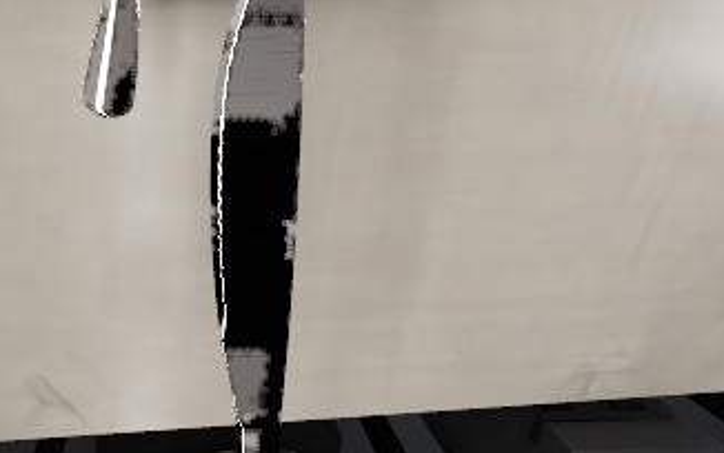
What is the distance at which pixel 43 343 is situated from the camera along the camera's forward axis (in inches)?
9.33

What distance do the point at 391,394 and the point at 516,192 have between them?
183 mm

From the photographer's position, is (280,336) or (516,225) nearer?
(280,336)

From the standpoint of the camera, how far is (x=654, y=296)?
16.76 inches

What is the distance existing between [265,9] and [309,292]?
25.0cm

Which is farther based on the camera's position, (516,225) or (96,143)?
(516,225)

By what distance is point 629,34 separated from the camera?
319 millimetres

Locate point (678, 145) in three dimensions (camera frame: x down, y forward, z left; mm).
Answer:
(-62, 371, -200)

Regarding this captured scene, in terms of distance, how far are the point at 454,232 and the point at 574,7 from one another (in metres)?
0.156

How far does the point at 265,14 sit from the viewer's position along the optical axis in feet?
0.231

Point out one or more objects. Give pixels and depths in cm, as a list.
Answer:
- silver fork (107,43): 11.9 cm

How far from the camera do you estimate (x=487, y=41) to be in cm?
28.2

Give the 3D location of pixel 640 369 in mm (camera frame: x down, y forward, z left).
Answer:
(115, 457, -210)

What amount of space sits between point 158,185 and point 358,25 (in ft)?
0.507

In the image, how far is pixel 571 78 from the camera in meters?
0.316

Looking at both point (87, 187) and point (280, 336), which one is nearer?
point (280, 336)

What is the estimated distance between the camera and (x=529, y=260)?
1.198ft

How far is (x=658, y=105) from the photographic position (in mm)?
351
